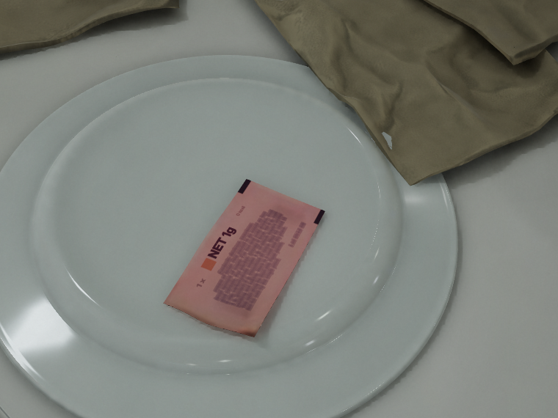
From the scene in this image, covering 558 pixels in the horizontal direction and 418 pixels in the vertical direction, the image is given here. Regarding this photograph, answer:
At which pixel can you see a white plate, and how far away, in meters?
(84, 290), 0.266 meters

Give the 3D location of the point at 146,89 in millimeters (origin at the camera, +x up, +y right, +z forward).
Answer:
(53, -59, 339)

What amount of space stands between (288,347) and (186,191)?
77 mm

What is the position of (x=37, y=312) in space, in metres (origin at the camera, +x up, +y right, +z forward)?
(-0.037, -0.087, 0.270)

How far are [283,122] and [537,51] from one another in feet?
0.43

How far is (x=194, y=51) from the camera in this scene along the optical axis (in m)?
0.37

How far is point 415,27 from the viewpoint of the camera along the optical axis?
365 millimetres

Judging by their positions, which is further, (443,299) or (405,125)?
(405,125)

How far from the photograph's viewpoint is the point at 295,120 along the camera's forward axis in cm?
31.6

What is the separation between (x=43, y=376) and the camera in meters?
0.26

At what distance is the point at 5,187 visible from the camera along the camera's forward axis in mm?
308

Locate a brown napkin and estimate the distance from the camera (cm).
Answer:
(340,15), 36.2 cm

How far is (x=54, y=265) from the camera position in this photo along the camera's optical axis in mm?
273

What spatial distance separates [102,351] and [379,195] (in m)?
0.12

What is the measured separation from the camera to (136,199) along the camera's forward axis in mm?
290

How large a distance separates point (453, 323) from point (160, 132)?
0.14m

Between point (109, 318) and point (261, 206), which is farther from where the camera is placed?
point (261, 206)

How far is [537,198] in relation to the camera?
0.31 m

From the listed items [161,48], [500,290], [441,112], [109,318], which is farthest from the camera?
[161,48]

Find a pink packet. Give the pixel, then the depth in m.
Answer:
[242, 245], 0.274 m
